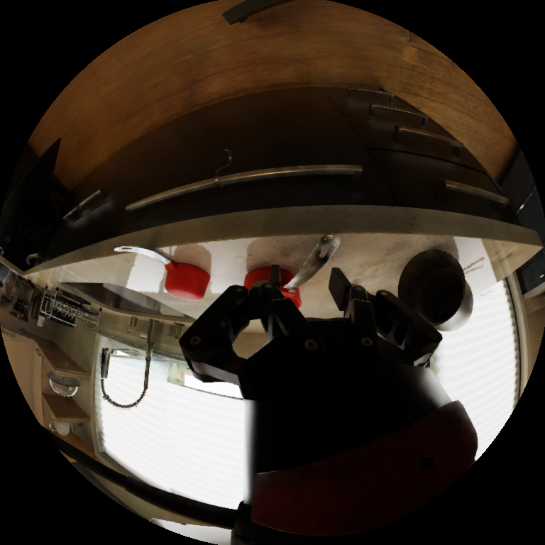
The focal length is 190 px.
you're the gripper. is the kitchen cabinet drawers at pixel column 366, row 133 less than 10 cm from your fingertips? No.
Up or down from the gripper's aim in the wrist cam: how far to the spot at pixel column 454, row 158? Answer in a sentence. In the gripper's frame, the spot at pixel column 454, row 158 sits relative to its pointing line, up or down, at 19.3 cm up.
The spot at pixel column 454, row 158: still ahead of the fingertips after they advance 6 cm in the direction they face? Yes.
My fingers need to get to the spot at pixel column 359, row 193. Left or right, up or down, forward or back, by how much each? Answer in a sentence. For the jaws to reach the spot at pixel column 359, row 193, they need to travel 6.9 cm to the right, 7.6 cm up and 5.8 cm forward.
Advance the TCP 4 cm along its approach direction: would it remain short of the spot at pixel column 164, row 216? Yes.
lateral delta fingertips to the spot at pixel column 454, row 158
Answer in a sentence. Relative to the jaws, the side-to-side position of the spot at pixel column 454, row 158 is 33.2 cm to the right.
